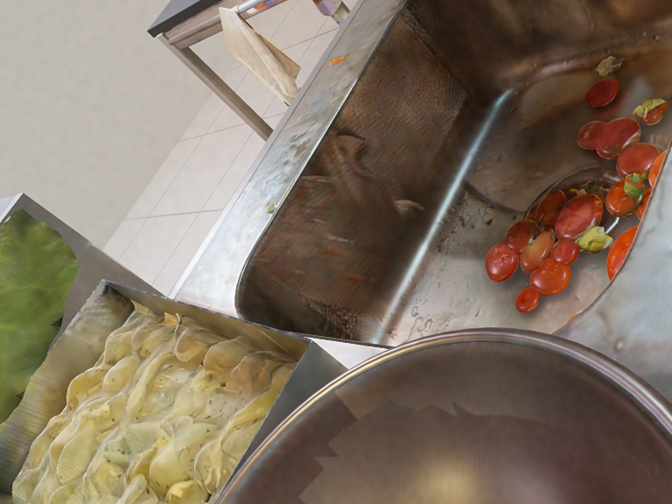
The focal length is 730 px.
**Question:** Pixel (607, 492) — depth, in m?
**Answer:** 0.275 m

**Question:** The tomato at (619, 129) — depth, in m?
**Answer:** 0.668 m

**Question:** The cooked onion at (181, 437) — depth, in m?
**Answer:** 0.512 m

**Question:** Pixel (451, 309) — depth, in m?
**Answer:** 0.692 m

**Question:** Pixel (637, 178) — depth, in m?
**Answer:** 0.611 m

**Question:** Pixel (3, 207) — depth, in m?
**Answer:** 1.745 m

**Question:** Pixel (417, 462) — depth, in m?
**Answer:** 0.344 m

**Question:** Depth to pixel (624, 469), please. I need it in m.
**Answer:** 0.262 m

